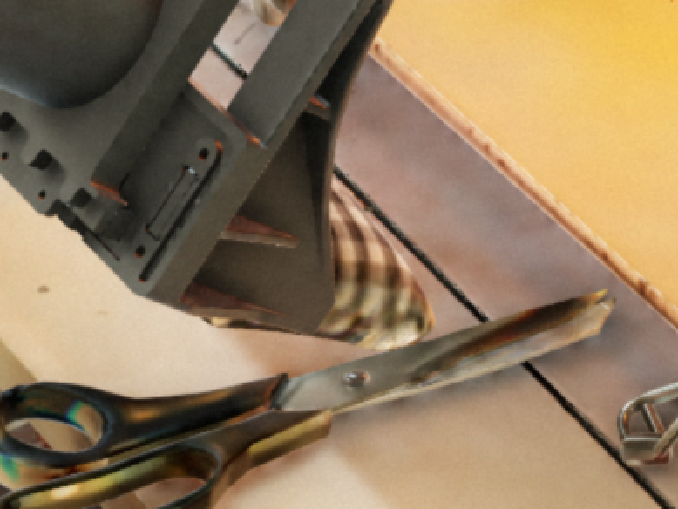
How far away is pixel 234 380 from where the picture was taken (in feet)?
3.828

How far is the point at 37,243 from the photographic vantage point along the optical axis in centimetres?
121.9

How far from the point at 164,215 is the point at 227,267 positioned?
0.039 metres

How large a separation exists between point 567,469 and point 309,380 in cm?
7.9

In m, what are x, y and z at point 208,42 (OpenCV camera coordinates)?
(-0.033, -0.053, 1.010)

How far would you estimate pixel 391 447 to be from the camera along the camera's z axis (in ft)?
3.751

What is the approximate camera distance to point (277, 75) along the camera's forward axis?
3.317 ft

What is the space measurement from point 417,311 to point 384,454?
5.4 centimetres

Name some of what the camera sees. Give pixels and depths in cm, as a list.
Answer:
- black handled scissors (267, 433): 112.8 cm

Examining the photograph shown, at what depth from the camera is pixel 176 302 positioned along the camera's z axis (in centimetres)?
101.9

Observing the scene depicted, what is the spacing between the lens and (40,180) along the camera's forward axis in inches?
40.61

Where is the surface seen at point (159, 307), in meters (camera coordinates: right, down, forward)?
(-0.053, 0.016, 1.194)

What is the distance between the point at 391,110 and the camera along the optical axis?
1277mm

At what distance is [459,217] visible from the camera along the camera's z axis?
1.231 meters

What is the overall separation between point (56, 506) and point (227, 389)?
6.4 cm

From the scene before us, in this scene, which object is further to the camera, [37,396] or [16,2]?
[37,396]
